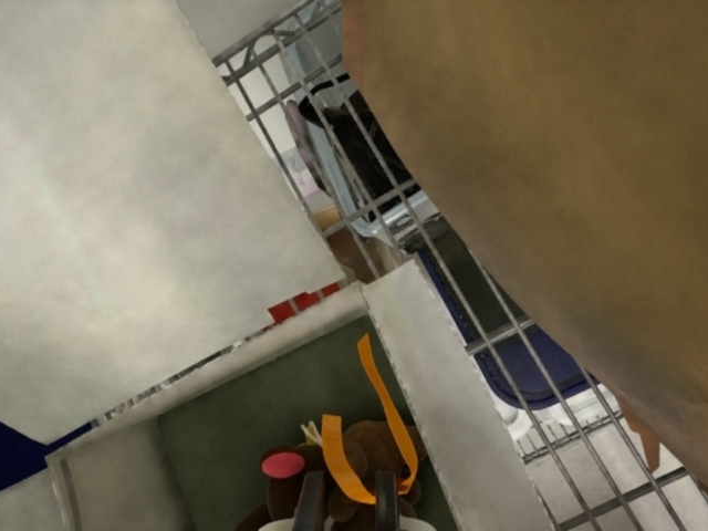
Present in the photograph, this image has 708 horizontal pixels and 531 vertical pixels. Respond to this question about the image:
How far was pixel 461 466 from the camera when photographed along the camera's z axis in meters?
0.15

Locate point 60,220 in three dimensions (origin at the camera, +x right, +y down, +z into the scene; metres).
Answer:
(-0.086, -0.013, 0.139)

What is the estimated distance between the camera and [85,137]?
12.8 cm

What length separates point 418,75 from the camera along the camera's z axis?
0.728ft

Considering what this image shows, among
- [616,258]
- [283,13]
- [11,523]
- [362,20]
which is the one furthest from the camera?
[283,13]

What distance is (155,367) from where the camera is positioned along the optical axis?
0.17 m

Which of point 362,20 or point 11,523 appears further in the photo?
point 362,20

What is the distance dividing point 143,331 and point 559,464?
0.24 m

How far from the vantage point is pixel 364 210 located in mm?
312

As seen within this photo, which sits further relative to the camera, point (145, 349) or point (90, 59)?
point (145, 349)

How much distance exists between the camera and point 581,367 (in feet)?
0.89

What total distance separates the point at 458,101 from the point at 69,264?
0.528 feet

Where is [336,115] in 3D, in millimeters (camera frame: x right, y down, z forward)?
(-16, -139, 431)

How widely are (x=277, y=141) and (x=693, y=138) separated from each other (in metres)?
1.09

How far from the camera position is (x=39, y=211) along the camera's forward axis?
13.7 centimetres

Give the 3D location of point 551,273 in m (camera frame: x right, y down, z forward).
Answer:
(0.090, 0.004, 0.210)

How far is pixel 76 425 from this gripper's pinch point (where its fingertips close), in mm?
109

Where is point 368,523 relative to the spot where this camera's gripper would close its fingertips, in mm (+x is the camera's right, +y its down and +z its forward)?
(7, 13, 6)

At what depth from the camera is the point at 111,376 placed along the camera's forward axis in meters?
0.17

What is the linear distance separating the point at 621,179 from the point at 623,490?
3.257 feet

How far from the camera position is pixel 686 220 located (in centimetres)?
12.8

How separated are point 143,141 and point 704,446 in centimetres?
23.9

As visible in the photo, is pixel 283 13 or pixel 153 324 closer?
pixel 153 324

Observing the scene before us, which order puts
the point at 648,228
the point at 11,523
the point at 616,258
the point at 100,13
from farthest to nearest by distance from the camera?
1. the point at 11,523
2. the point at 616,258
3. the point at 648,228
4. the point at 100,13

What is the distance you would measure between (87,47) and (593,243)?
16.9 centimetres

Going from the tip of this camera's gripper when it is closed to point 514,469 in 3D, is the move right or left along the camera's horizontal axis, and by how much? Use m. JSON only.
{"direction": "right", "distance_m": 0.045}

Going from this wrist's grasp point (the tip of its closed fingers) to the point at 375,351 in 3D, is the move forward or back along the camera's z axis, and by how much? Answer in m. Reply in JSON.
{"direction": "forward", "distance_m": 0.041}
